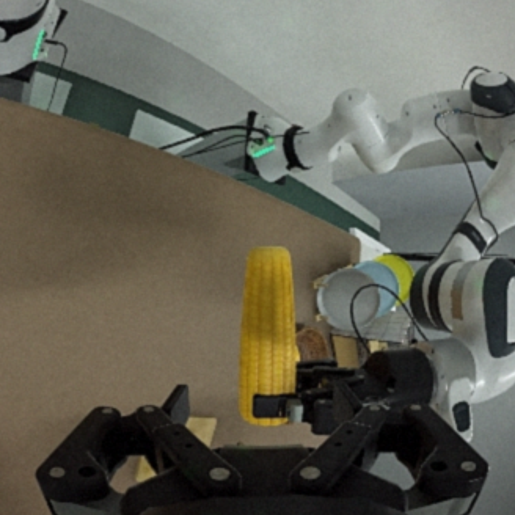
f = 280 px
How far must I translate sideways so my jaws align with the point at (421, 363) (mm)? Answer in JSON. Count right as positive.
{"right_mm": 155}
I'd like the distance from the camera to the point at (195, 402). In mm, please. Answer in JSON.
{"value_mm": 495}
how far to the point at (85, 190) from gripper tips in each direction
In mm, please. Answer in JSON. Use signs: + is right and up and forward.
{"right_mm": -258, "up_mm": 191, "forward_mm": 190}
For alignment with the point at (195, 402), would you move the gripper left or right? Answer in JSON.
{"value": "left"}
